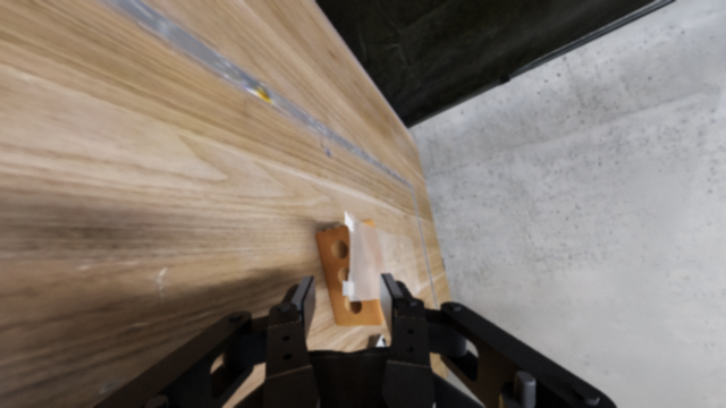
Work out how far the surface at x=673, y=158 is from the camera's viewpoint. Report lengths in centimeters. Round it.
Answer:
61 centimeters
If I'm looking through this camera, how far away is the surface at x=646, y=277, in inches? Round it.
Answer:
24 inches
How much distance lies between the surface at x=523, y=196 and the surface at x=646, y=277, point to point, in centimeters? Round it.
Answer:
34 centimeters
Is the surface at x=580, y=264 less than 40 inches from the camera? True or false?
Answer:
True
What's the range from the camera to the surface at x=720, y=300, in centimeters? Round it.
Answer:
55 centimeters
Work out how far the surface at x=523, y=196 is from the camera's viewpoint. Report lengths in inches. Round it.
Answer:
30 inches
